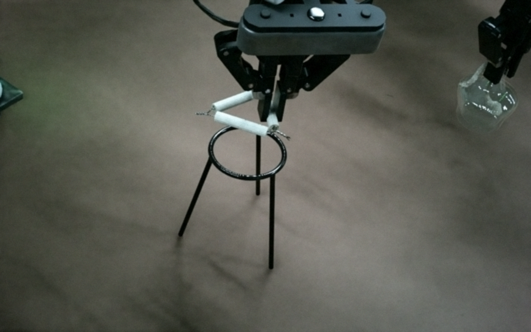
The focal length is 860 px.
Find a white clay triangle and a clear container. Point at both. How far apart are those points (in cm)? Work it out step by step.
White clay triangle: pixel (256, 128), depth ≈ 84.9 cm
Clear container: pixel (476, 107), depth ≈ 108.8 cm
Difference across the image ≈ 27.8 cm
Depth difference = 108.8 − 84.9 = 23.9 cm
Total distance = √(difference across the image² + depth difference²) = √(27.8² + 23.9²) = 36.7 cm
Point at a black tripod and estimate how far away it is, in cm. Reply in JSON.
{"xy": [210, 147], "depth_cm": 88.9}
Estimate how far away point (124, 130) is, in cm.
107.3
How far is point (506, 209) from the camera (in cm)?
106.7
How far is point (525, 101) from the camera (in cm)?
122.8
